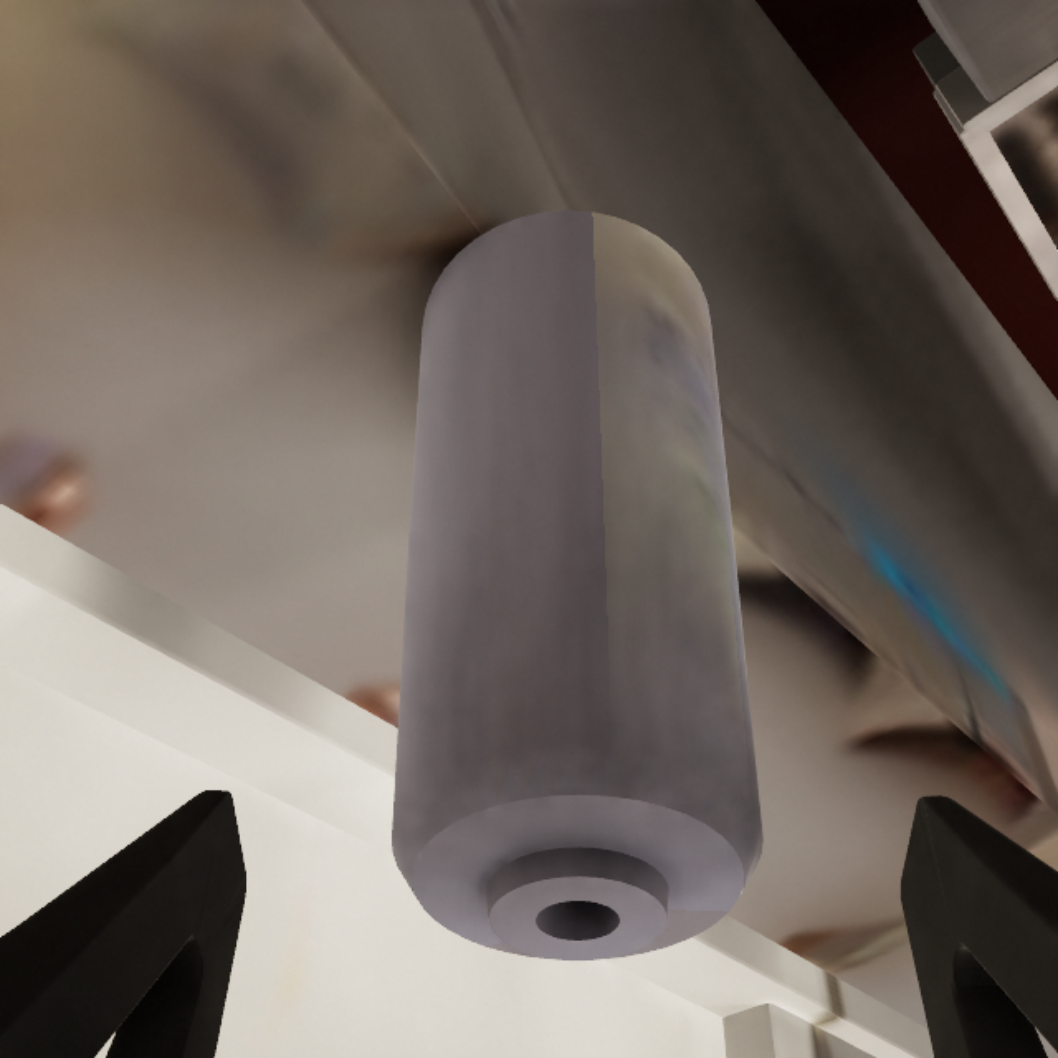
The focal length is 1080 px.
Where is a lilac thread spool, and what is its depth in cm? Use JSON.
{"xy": [539, 843], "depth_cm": 11.1}
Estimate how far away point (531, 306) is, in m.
0.159
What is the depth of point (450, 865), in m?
0.115
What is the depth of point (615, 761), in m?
0.107
